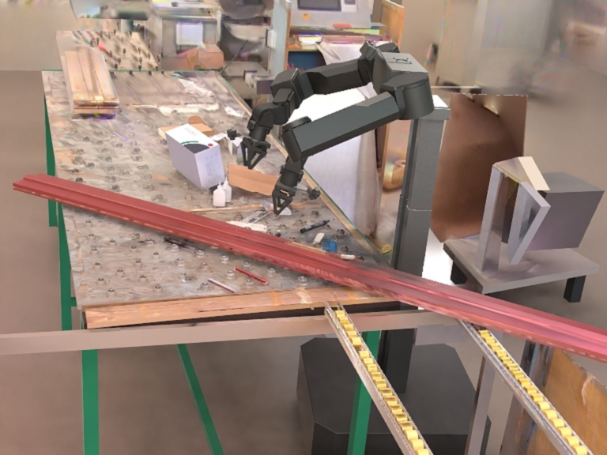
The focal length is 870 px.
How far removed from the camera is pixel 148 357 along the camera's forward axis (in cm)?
358.0

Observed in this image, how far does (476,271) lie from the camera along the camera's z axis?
161.06 inches

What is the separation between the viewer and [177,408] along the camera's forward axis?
3.27 m

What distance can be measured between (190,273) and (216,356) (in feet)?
4.30

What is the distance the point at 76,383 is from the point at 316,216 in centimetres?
124.8

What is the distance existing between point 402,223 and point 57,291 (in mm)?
1893

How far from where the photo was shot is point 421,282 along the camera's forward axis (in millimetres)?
2361

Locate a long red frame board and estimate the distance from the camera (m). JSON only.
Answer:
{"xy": [186, 223], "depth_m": 2.599}

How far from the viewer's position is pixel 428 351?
3334 millimetres

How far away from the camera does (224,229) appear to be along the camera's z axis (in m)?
2.56

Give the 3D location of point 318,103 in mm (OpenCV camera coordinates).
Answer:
(76, -612, 4279)

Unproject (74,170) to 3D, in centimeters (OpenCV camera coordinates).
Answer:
(-79.8, -20.0, 301.6)

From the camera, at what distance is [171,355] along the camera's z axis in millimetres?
3612

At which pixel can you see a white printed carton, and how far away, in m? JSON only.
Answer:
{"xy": [192, 159], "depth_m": 2.927}

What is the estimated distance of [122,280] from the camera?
2.31 meters

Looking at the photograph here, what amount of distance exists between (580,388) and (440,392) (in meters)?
0.80

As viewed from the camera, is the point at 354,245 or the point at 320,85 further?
the point at 320,85

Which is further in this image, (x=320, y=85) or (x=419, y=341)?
(x=320, y=85)

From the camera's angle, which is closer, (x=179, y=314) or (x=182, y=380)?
(x=179, y=314)
